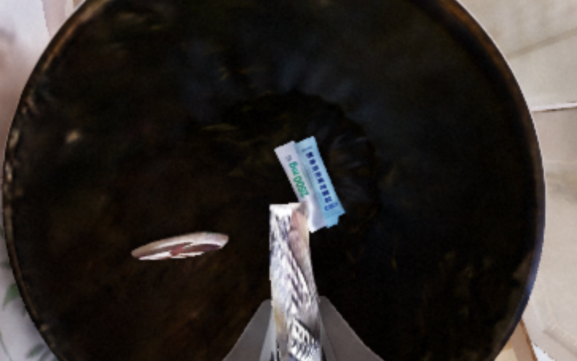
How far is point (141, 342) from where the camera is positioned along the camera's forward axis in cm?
21.1

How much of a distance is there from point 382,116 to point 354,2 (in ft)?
0.39

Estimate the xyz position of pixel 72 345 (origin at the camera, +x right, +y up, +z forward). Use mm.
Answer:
(-119, -92, 175)

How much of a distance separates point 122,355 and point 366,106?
0.26 meters

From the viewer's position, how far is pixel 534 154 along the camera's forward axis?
162 mm

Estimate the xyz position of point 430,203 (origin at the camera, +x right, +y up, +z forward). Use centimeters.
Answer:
(11.7, -2.0, 25.5)

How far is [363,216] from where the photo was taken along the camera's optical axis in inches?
13.51

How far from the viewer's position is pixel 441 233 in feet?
0.79

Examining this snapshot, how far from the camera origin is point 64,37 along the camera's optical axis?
154 mm

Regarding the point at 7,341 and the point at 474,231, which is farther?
the point at 474,231

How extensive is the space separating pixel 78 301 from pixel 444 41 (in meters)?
0.25

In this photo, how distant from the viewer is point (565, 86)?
0.926 ft

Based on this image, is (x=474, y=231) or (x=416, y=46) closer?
(x=416, y=46)

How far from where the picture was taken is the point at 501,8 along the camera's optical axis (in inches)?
12.46

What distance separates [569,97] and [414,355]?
26.6cm

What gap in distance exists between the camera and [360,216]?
0.35m
